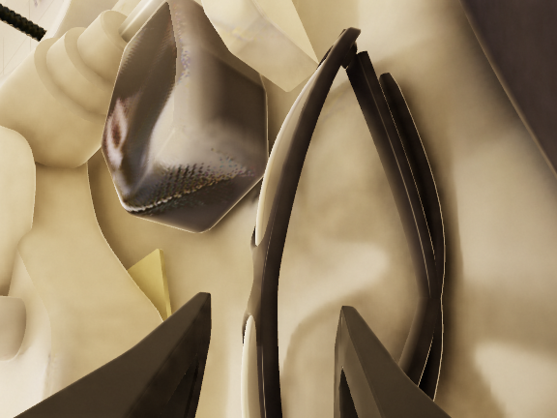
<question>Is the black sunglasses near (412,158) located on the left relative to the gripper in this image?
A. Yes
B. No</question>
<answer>B. No</answer>
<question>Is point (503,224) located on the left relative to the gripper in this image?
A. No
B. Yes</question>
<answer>A. No</answer>
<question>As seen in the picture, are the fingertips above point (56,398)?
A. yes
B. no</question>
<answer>A. yes</answer>
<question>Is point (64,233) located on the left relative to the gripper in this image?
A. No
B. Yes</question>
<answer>B. Yes</answer>
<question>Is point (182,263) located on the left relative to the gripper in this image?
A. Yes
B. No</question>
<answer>A. Yes</answer>
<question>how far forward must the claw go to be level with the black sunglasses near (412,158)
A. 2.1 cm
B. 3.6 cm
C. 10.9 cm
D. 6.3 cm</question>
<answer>B. 3.6 cm</answer>
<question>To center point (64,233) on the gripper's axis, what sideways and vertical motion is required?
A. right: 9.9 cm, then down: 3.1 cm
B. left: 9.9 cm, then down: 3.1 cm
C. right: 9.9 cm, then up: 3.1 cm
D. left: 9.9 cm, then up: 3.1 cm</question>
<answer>B. left: 9.9 cm, then down: 3.1 cm</answer>
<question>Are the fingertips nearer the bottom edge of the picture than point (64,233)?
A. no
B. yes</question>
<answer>B. yes</answer>
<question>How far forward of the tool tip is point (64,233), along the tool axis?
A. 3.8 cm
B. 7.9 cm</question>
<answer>B. 7.9 cm</answer>
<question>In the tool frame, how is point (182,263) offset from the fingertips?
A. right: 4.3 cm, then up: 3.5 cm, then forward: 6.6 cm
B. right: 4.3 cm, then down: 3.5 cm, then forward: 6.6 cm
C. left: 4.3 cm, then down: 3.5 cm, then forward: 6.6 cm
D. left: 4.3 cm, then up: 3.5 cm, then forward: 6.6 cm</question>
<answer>C. left: 4.3 cm, then down: 3.5 cm, then forward: 6.6 cm</answer>
